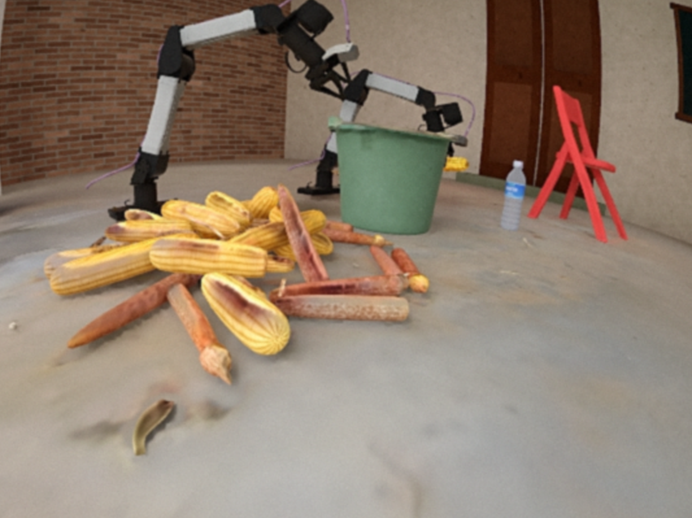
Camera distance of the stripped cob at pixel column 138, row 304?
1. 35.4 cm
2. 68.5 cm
1. 35.4 cm
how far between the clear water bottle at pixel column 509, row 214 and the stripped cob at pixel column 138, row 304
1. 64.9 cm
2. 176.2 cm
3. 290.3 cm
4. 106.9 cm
4. 106.9 cm
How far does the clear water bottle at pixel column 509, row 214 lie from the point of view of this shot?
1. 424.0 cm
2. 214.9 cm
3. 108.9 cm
3. 108.9 cm
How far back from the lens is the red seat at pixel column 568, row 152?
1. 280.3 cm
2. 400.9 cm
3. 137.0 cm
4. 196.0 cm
3. 137.0 cm
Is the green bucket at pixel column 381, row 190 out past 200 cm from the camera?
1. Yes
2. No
2. No
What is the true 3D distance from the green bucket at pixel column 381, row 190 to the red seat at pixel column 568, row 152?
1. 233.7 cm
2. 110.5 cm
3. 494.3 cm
2. 110.5 cm
